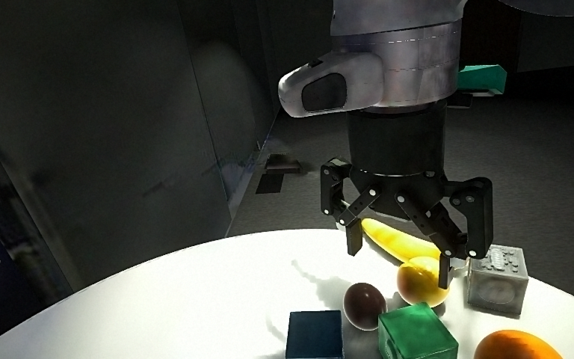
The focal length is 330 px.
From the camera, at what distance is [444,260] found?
0.912 ft

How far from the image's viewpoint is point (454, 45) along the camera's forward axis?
213 mm

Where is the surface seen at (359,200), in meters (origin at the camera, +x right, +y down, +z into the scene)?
(0.066, 0.019, 0.303)

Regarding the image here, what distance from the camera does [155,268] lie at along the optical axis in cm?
55.6

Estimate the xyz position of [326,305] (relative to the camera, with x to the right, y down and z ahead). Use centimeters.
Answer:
(5.1, 16.4, 43.4)

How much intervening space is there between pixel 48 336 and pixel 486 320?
0.560m

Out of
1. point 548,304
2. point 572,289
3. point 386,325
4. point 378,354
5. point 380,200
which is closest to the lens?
point 380,200

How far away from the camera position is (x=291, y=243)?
0.565m

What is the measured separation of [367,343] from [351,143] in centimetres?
24.3

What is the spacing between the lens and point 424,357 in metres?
0.305

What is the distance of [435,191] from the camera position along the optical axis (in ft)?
0.845

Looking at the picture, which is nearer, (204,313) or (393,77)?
(393,77)

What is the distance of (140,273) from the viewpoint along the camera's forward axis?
54.9 centimetres

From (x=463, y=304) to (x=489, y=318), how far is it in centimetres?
3.1

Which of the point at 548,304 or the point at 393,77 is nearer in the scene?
the point at 393,77

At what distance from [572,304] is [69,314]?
2.153ft

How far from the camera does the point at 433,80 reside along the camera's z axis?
0.213 m

